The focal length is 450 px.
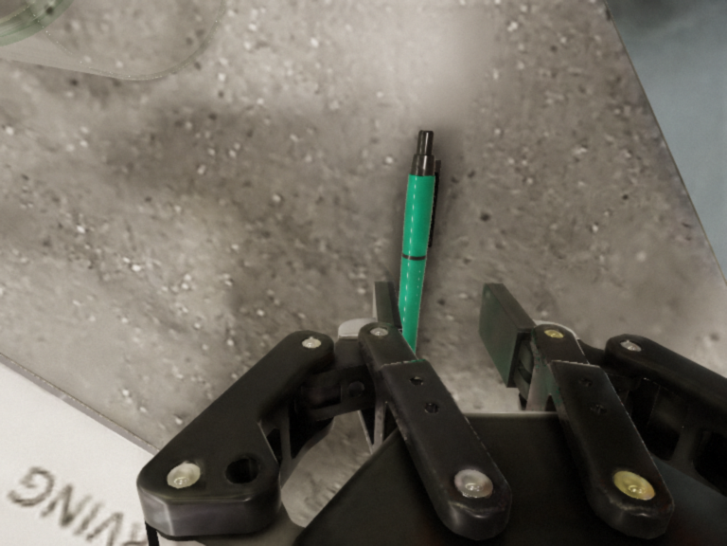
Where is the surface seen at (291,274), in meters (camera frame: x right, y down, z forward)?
(-0.034, 0.001, 0.212)

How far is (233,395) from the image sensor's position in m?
0.095

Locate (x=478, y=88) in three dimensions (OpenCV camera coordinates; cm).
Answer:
(4.8, -7.6, 18.5)

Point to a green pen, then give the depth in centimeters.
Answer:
[418,181], 18.7 centimeters

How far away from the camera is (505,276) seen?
21.6 cm

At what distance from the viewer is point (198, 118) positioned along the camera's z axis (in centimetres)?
18.6

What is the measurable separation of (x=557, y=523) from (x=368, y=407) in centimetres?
6.1

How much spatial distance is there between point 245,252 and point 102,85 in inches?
3.45

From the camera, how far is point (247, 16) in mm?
174

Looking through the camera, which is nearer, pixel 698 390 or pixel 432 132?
pixel 698 390

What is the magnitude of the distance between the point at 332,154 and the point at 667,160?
14.8 cm

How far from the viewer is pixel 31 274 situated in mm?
209

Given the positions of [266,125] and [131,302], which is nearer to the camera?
[266,125]

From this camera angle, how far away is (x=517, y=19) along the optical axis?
0.177m

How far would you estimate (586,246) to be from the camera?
212 millimetres

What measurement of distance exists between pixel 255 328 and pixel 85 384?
0.095 m

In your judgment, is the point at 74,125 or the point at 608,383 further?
the point at 74,125

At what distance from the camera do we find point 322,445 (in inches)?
9.81
